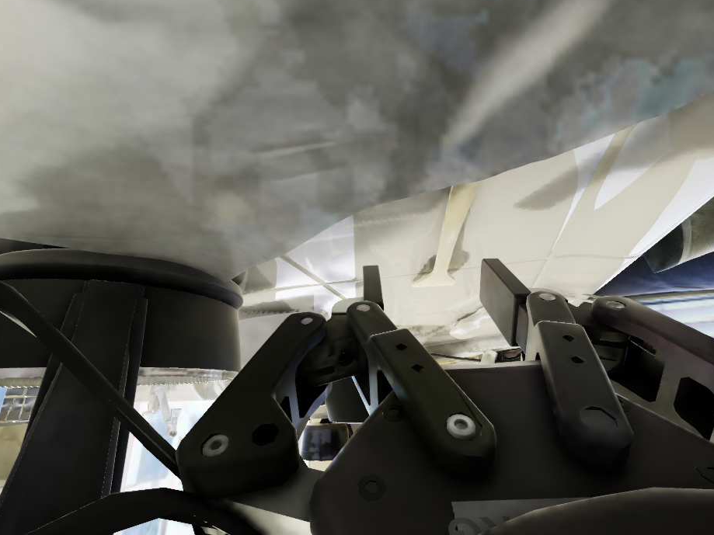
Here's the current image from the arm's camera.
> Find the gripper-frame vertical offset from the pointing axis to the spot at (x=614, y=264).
0.6 inches down.
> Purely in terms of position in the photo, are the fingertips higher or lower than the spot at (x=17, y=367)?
Higher.
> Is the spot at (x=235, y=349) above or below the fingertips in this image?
Below.
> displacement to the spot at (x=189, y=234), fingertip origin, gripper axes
4.3 inches left / 0.8 inches up / 0.2 inches forward.
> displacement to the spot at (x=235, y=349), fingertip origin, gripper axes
4.3 inches left / 2.6 inches down / 1.6 inches forward.
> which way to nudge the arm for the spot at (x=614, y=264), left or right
Right.
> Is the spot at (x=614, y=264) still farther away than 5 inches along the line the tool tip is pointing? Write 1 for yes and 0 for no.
0
